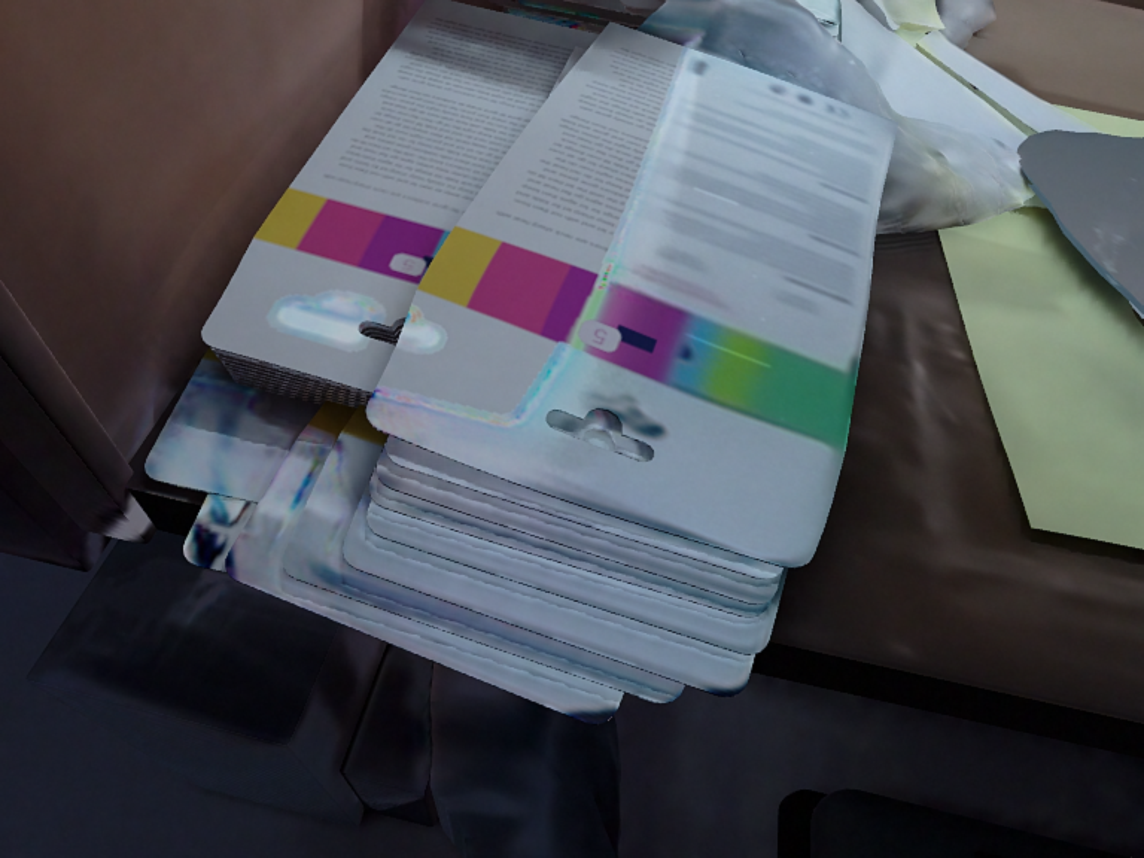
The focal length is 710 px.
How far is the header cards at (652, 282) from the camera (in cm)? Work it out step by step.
Physical size ≈ 14.9 cm
Edge pixels: (460, 218), (860, 353)
Size in the image = √((860 - 460)² + (353 - 218)²) = 422 px
Depth = focal length · physical size / size in the image = 710 · 14.9 / 422 = 25.1 cm
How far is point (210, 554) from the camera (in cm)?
20.5
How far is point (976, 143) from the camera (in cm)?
36.6
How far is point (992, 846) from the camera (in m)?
0.687
